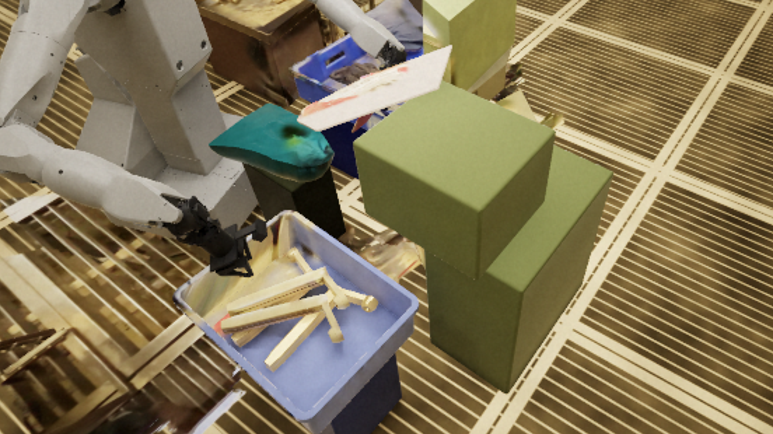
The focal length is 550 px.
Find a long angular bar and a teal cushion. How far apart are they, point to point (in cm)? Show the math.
Long angular bar: pixel (277, 353), depth ≈ 134.4 cm
Teal cushion: pixel (259, 135), depth ≈ 171.9 cm
Offset across the image ≈ 59.0 cm
Depth offset = 171.9 - 134.4 = 37.5 cm
Distance = sqrt(offset across the image^2 + depth offset^2) = sqrt(59.0^2 + 37.5^2) = 69.9 cm
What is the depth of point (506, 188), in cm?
117.5
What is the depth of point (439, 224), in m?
1.237
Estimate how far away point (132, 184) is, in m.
1.107
